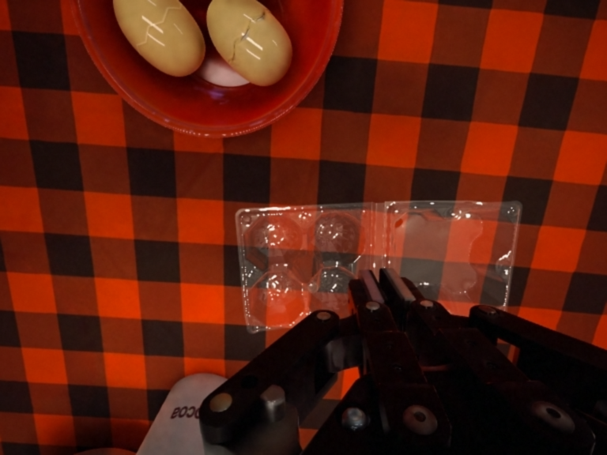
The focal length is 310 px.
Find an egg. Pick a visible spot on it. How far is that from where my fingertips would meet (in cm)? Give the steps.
Where the fingertips would meet: at (373, 286), depth: about 16.7 cm
Egg: at (152, 34), depth: about 19.8 cm
Forward = object depth - fingertip depth = 19.8 - 16.7 = 3.1 cm
Right of the fingertips: about -13.3 cm
Down from the fingertips: about -15.4 cm
Distance = sqrt(forward^2 + right^2 + down^2) = sqrt(3.1^2 + (-13.3)^2 + (-15.4)^2) = 20.6 cm
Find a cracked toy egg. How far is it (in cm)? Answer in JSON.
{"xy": [221, 32], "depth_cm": 20.2}
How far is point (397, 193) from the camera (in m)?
0.27
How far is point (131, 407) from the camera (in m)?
0.33
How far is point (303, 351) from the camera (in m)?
0.10
